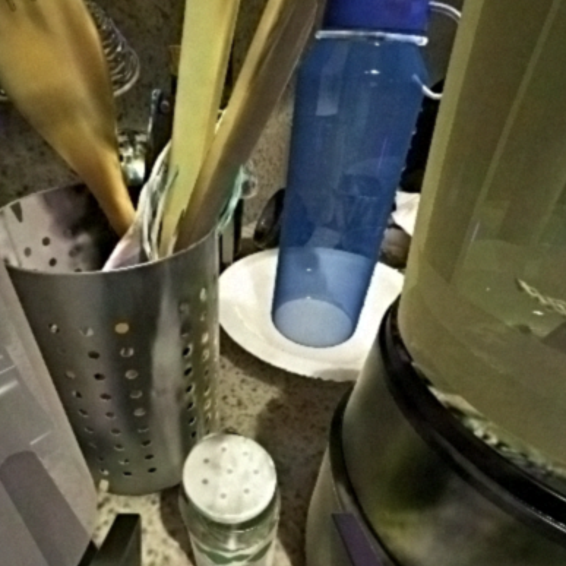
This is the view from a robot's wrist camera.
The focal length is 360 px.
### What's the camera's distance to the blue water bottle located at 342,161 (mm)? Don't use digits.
two hundred seventy-three millimetres

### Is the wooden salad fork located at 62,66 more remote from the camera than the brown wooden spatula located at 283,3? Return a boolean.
true

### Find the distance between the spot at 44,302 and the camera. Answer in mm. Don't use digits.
one hundred forty-one millimetres

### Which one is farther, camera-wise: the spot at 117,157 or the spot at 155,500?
the spot at 155,500

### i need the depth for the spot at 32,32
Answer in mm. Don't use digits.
one hundred sixty millimetres

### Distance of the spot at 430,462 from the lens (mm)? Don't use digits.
one hundred nineteen millimetres

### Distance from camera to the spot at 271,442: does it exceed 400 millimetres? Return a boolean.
false

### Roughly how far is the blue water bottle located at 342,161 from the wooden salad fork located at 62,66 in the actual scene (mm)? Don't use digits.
one hundred eighty-two millimetres

